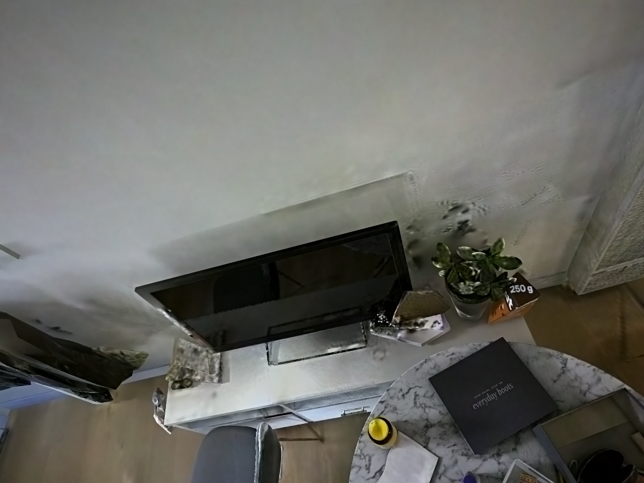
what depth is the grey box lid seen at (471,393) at Approximately 1.28 m.
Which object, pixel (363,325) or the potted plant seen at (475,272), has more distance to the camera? It's pixel (363,325).
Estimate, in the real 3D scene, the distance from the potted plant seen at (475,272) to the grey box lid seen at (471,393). Approximately 0.41 m.
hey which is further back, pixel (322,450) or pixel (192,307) Pixel (322,450) is the farther one.
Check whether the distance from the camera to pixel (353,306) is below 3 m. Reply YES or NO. YES
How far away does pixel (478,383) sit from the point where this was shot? It's about 1.29 m away.
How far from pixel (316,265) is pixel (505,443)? 0.84 m
